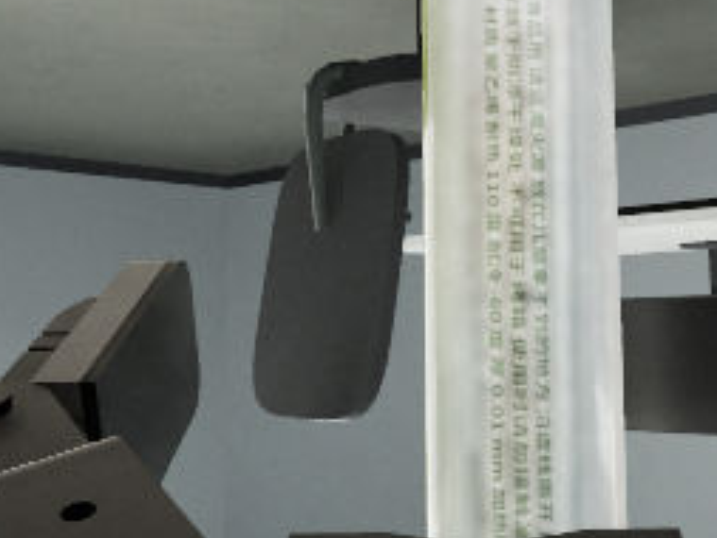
- How far back from the lens is the surface at 352,406?
Options: 104.9 centimetres | 204.7 centimetres
- 204.7 centimetres
- closest to cam between the surface at 449,349 and the surface at 160,346?
Options: the surface at 449,349 | the surface at 160,346
- the surface at 160,346
- closer one? the surface at 511,233 / the surface at 160,471
Options: the surface at 160,471 | the surface at 511,233
- the surface at 160,471
- How much farther from the viewer is the surface at 477,213 than the surface at 182,417?
Options: 10.3 centimetres | 35.2 centimetres | 5.6 centimetres | 19.1 centimetres
- 5.6 centimetres
